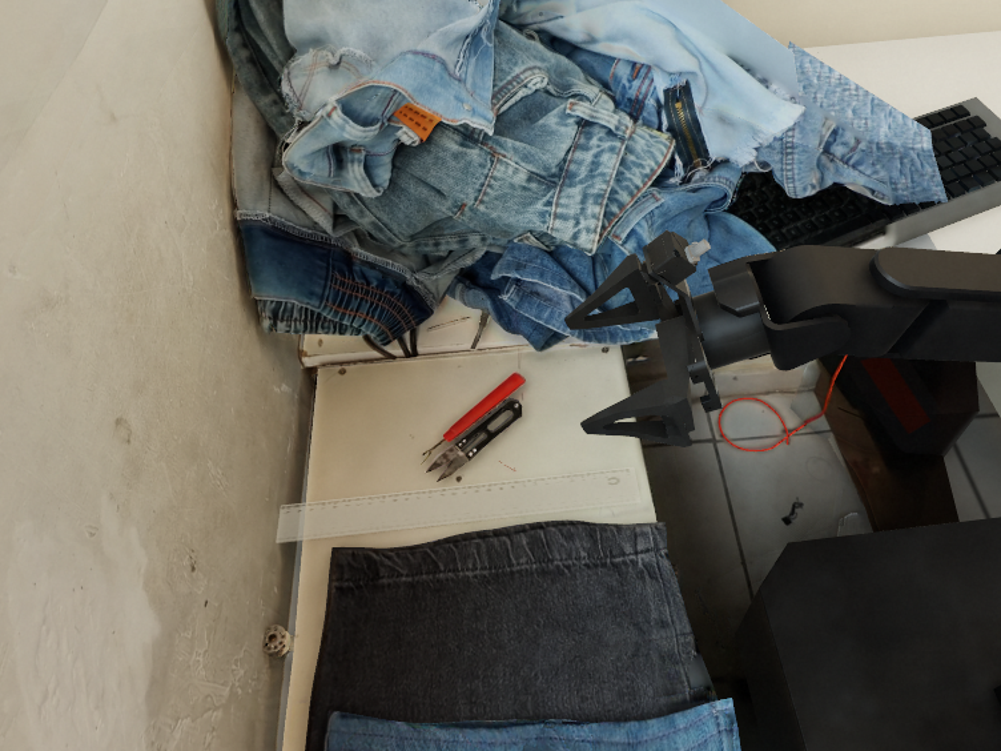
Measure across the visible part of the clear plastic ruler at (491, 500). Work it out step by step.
True span ≈ 30.3 cm
Opposite edges: (278, 524), (637, 484)
Apparent span = sqrt((637 - 278)^2 + (524 - 484)^2) = 361 px
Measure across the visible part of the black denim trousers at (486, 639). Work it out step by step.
True span ≈ 28.8 cm
Opposite edges: (308, 714), (670, 563)
Apparent span = sqrt((670 - 308)^2 + (714 - 563)^2) = 392 px
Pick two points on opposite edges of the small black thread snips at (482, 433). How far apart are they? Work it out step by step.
True span ≈ 9.0 cm
Opposite edges: (443, 466), (520, 403)
Apparent span = sqrt((520 - 443)^2 + (466 - 403)^2) = 99 px
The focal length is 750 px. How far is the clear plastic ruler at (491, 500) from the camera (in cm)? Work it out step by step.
Distance = focal length * true span / apparent span = 750 * 30.3 / 361 = 63.0 cm
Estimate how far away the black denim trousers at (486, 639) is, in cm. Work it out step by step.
Distance = focal length * true span / apparent span = 750 * 28.8 / 392 = 55.1 cm
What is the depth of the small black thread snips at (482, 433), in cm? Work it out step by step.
Distance = focal length * true span / apparent span = 750 * 9.0 / 99 = 68.2 cm
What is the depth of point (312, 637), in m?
0.574
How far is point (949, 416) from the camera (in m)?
1.353
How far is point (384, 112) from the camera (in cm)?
54.6
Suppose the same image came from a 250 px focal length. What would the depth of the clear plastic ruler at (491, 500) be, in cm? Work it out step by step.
Distance = focal length * true span / apparent span = 250 * 30.3 / 361 = 21.0 cm
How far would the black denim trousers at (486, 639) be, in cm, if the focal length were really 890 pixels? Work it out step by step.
Distance = focal length * true span / apparent span = 890 * 28.8 / 392 = 65.4 cm
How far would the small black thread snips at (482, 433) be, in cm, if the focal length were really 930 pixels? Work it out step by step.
Distance = focal length * true span / apparent span = 930 * 9.0 / 99 = 84.5 cm
